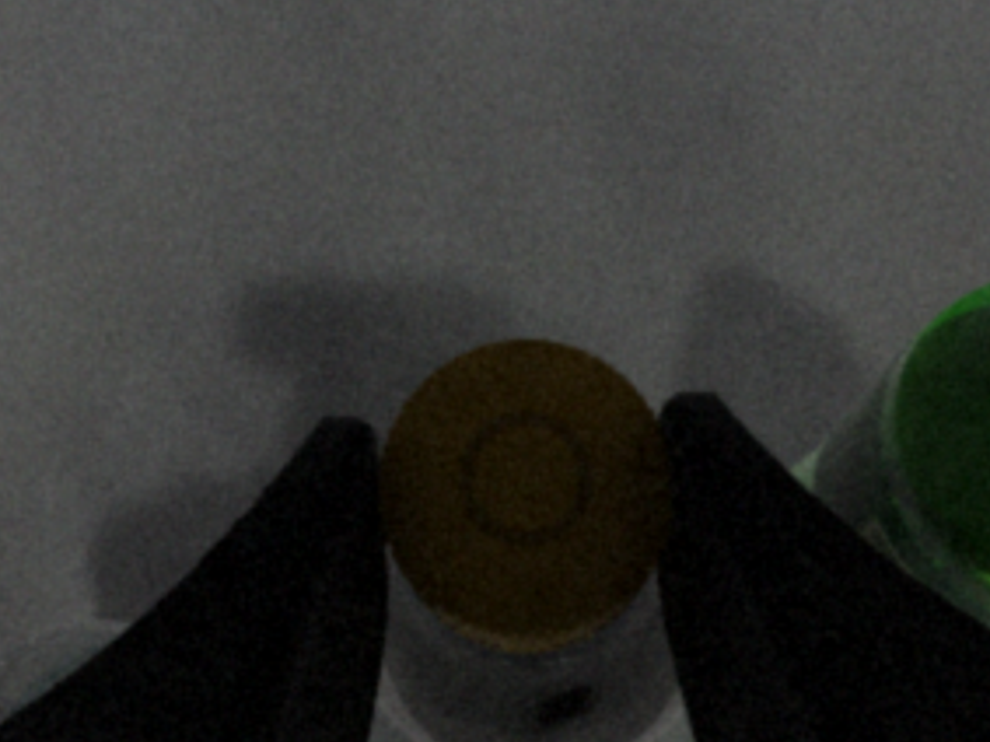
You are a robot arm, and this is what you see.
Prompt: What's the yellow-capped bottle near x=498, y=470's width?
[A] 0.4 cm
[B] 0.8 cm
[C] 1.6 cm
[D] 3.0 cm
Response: [D]

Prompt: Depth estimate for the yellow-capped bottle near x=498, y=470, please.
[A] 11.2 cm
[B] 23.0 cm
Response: [A]

